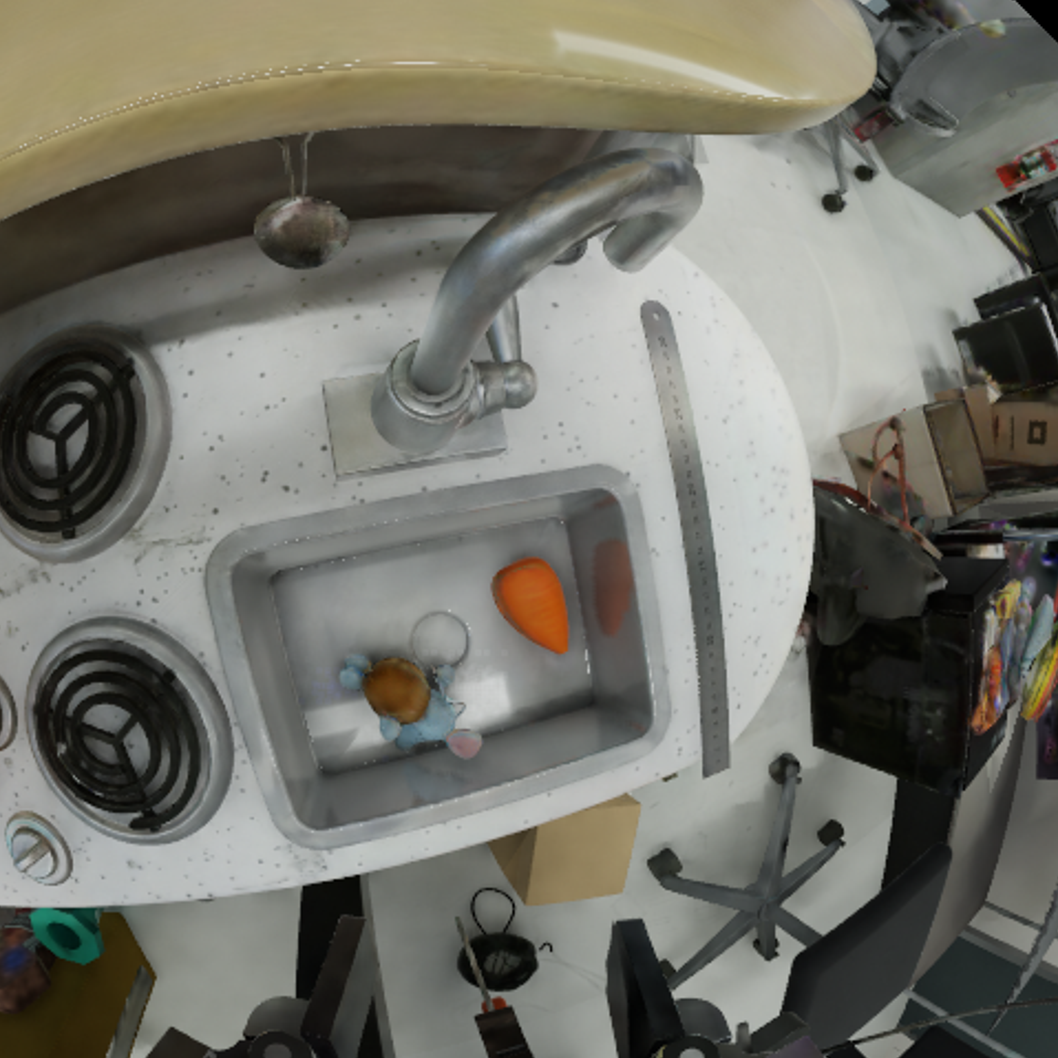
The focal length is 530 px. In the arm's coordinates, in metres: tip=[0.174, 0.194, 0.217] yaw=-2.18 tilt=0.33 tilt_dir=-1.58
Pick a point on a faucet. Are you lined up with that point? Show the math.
Faucet: pixel (593, 206)
Spot straight below the gripper: (402, 710)
Offset right in the picture ≈ 0.022 m
Offset up in the picture ≈ 0.174 m
Picture right, in the arm's axes = (cos(yaw), sin(yaw)) = (cos(-2.18), sin(-2.18)) = (-0.572, -0.820)
Picture up, in the arm's axes = (-sin(yaw), cos(yaw)) = (0.820, -0.572)
Move = offset right * picture right + offset up * picture up = 0.022 * (-0.572, -0.820) + 0.174 * (0.820, -0.572) = (0.130, -0.118) m
Target = tip + move = (0.174, 0.194) + (0.130, -0.118) = (0.304, 0.076) m
Distance to move = sqrt(0.130^2 + (-0.118)^2) = 0.176 m
Lined up (within 0.02 m)? 0.176 >= 0.02, so no
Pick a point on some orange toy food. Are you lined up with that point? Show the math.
Orange toy food: pixel (535, 606)
Spot straight below the gripper: (402, 710)
Offset right in the picture ≈ 0.090 m
Offset up in the picture ≈ 0.060 m
Picture right, in the arm's axes = (cos(yaw), sin(yaw)) = (cos(-2.18), sin(-2.18)) = (-0.572, -0.820)
Picture up, in the arm's axes = (-sin(yaw), cos(yaw)) = (0.820, -0.572)
Move = offset right * picture right + offset up * picture up = 0.090 * (-0.572, -0.820) + 0.060 * (0.820, -0.572) = (-0.002, -0.108) m
Target = tip + move = (0.174, 0.194) + (-0.002, -0.108) = (0.172, 0.086) m
Distance to move = sqrt((-0.002)^2 + (-0.108)^2) = 0.108 m
Lined up (within 0.02 m)? 0.108 >= 0.02, so no
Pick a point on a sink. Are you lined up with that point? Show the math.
Sink: pixel (303, 630)
Spot straight below the gripper: (402, 710)
Offset right in the picture ≈ -0.061 m
Offset up in the picture ≈ 0.045 m
Picture right, in the arm's axes = (cos(yaw), sin(yaw)) = (cos(-2.18), sin(-2.18)) = (-0.572, -0.820)
Picture up, in the arm's axes = (-sin(yaw), cos(yaw)) = (0.820, -0.572)
Move = offset right * picture right + offset up * picture up = -0.061 * (-0.572, -0.820) + 0.045 * (0.820, -0.572) = (0.072, 0.024) m
Target = tip + move = (0.174, 0.194) + (0.072, 0.024) = (0.246, 0.218) m
Distance to move = sqrt(0.072^2 + 0.024^2) = 0.076 m
Lined up (within 0.02 m)? 0.076 >= 0.02, so no
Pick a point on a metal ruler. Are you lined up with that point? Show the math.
Metal ruler: pixel (685, 429)
Spot straight below the gripper: (402, 710)
Offset right in the picture ≈ 0.177 m
Offset up in the picture ≈ 0.176 m
Picture right, in the arm's axes = (cos(yaw), sin(yaw)) = (cos(-2.18), sin(-2.18)) = (-0.572, -0.820)
Picture up, in the arm's axes = (-sin(yaw), cos(yaw)) = (0.820, -0.572)
Move = offset right * picture right + offset up * picture up = 0.177 * (-0.572, -0.820) + 0.176 * (0.820, -0.572) = (0.043, -0.246) m
Target = tip + move = (0.174, 0.194) + (0.043, -0.246) = (0.217, -0.052) m
Distance to move = sqrt(0.043^2 + (-0.246)^2) = 0.250 m
Lined up (within 0.02 m)? 0.250 >= 0.02, so no
